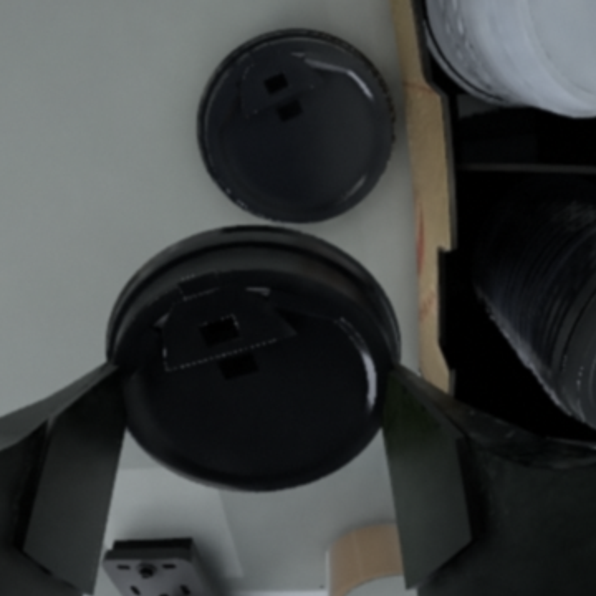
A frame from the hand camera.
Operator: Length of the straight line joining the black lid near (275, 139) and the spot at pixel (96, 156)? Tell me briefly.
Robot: I'd say 3 inches.
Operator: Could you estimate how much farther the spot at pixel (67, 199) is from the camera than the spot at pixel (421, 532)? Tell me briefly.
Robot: Depth difference is 5 inches.
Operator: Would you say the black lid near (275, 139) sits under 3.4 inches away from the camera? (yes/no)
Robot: No
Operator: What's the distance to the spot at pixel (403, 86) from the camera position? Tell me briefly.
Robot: Close to 9 inches.
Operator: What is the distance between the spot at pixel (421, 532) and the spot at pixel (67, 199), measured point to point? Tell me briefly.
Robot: My estimate is 8 inches.
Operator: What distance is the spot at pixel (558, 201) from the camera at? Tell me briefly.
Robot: 8 inches.
